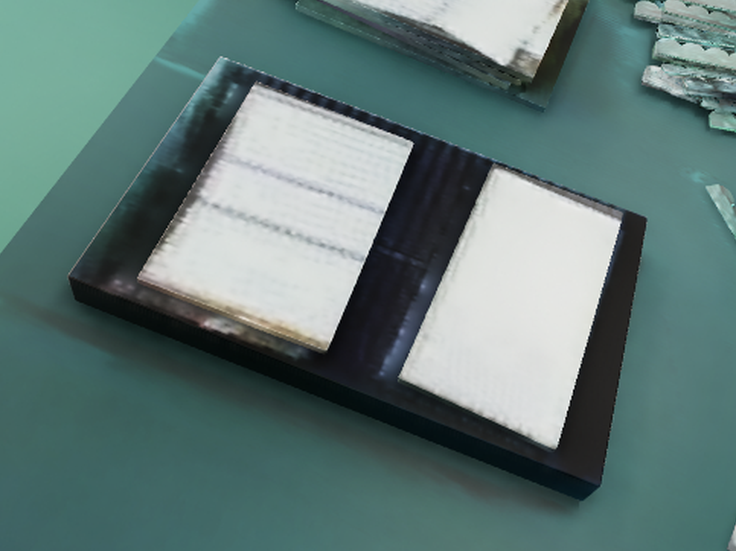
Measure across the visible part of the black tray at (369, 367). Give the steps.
True span ≈ 42.7 cm
Opposite edges: (140, 171), (621, 362)
Span in the image = √((621 − 140)² + (362 − 171)²) = 518 px
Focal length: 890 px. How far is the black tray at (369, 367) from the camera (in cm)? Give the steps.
Distance from the camera = focal length × true span ÷ span in the image = 890 × 42.7 ÷ 518 = 73.4 cm
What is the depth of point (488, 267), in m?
0.74
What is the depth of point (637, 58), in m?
0.97
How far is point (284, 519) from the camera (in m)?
0.65
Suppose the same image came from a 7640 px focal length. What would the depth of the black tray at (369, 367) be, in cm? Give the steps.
Distance from the camera = focal length × true span ÷ span in the image = 7640 × 42.7 ÷ 518 = 629.8 cm
